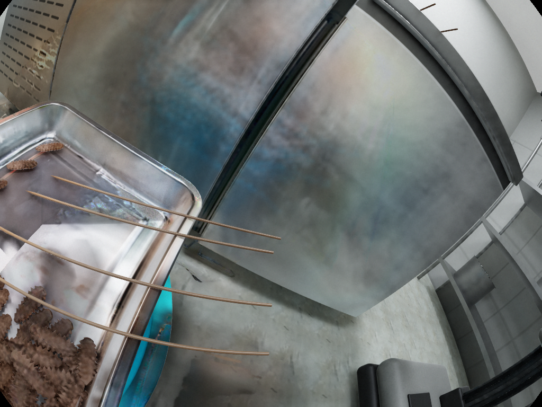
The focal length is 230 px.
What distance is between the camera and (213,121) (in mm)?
388

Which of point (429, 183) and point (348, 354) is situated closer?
point (429, 183)

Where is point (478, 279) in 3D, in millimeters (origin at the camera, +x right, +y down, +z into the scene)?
(1534, 562, 1113)

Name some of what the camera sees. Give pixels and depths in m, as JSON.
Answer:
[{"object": "tan skewer", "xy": [32, 297], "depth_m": 0.089}]

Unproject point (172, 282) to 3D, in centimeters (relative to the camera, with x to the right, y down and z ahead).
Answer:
(-25.9, 20.9, 53.5)

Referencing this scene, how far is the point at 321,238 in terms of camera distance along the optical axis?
0.500 meters

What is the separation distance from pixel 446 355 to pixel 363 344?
1.032 m

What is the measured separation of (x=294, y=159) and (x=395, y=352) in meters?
1.022

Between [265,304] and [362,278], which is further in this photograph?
[362,278]

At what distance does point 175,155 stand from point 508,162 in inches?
30.89

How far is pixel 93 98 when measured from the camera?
0.368m

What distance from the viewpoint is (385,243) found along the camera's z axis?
491 millimetres

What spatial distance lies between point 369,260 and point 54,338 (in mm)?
598

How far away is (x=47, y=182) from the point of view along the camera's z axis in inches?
6.86

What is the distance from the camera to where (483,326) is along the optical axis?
40.11 inches

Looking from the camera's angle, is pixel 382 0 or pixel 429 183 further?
pixel 429 183

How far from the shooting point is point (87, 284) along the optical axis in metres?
0.150

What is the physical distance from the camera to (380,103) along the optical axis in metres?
0.338
